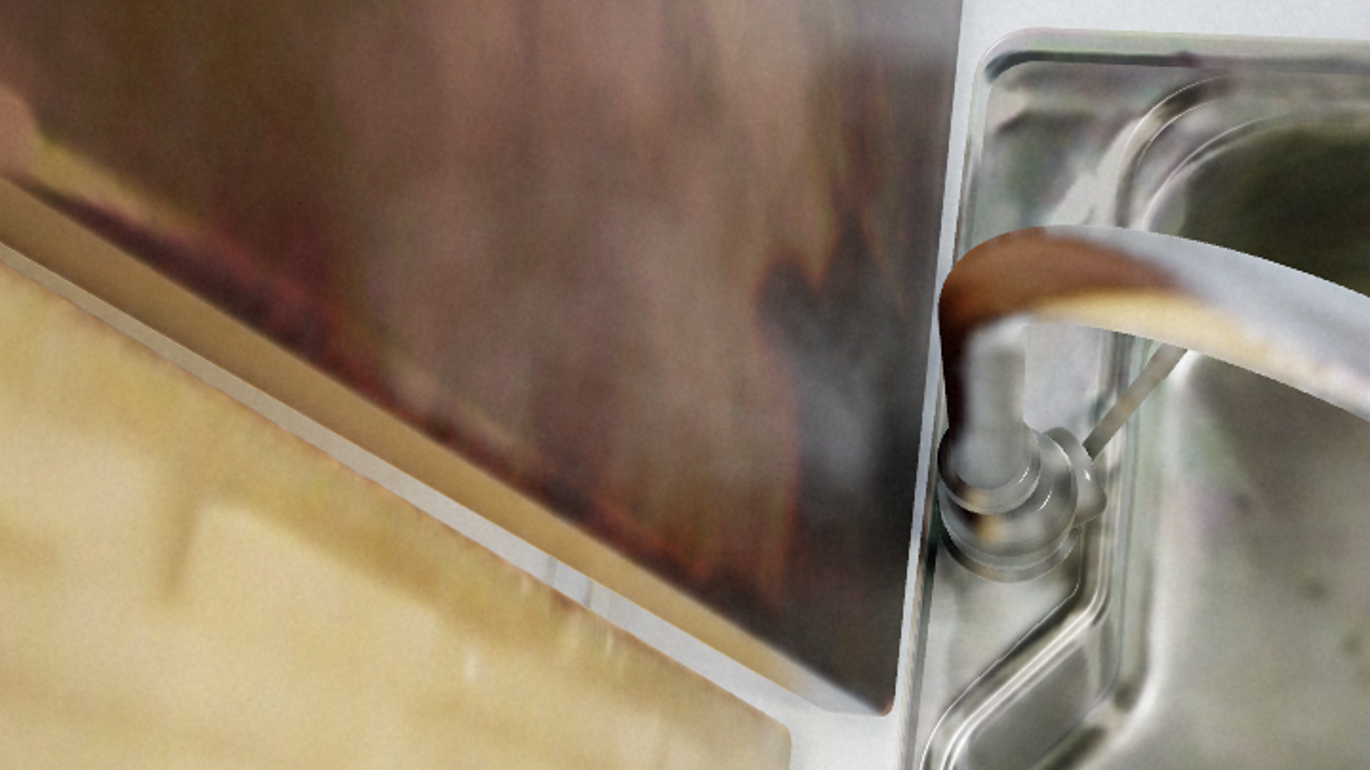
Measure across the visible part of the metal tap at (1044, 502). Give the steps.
Physical size ≈ 5.9 cm
Edges: (937, 502), (1106, 502)
Size in pixels = 1106 - 937 = 169 px
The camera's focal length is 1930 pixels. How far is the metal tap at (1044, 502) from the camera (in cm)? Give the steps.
Depth = focal length × physical size / size in pixels = 1930 × 5.9 / 169 = 67.4 cm
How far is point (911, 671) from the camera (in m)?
0.68
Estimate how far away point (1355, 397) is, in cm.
39.0
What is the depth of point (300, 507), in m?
0.36
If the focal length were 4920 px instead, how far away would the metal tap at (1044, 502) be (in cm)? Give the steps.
Depth = focal length × physical size / size in pixels = 4920 × 5.9 / 169 = 171.8 cm
